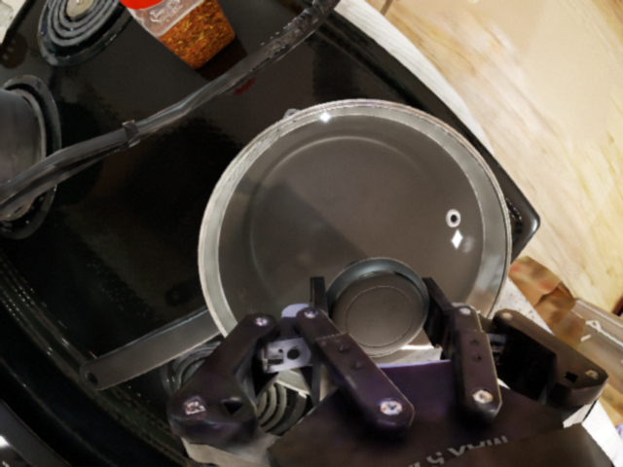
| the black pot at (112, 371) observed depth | 22.5 cm |
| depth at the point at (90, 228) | 31.7 cm |
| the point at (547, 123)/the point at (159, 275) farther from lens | The point at (547, 123) |
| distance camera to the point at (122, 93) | 28.9 cm |
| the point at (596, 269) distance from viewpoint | 126.6 cm |
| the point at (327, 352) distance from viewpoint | 9.0 cm |
